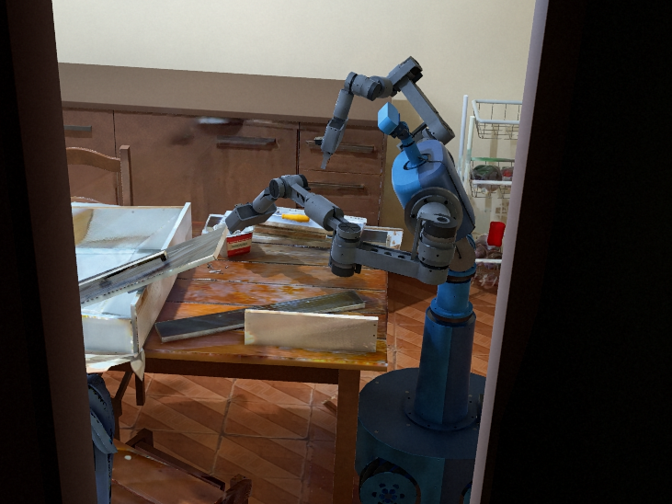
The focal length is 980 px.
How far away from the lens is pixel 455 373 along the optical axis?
313.8cm

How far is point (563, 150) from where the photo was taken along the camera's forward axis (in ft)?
4.361

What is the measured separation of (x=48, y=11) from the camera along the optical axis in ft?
4.541

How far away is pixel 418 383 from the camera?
3226 millimetres

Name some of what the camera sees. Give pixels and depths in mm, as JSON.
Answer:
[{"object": "beige panel", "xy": [290, 329], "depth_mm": 2590}, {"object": "black wooden board", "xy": [170, 327], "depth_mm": 2648}]

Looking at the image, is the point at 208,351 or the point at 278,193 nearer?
the point at 208,351

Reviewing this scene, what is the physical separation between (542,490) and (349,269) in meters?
1.167

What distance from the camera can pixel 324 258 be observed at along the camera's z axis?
307.9 cm

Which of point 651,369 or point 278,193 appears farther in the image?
point 278,193

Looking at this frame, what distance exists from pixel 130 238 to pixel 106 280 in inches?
17.46

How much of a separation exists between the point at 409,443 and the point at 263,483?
0.552m

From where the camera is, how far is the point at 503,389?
1.511 m

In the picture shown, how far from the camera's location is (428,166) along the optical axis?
282.9 cm

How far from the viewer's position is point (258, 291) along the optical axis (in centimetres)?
287.9

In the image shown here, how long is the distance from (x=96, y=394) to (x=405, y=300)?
2.596 m

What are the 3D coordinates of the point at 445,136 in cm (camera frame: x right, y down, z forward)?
(36.1, -38.1, 322.7)

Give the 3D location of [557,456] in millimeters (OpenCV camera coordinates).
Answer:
(354, 327, 1559)

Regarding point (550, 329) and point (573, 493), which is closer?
point (550, 329)
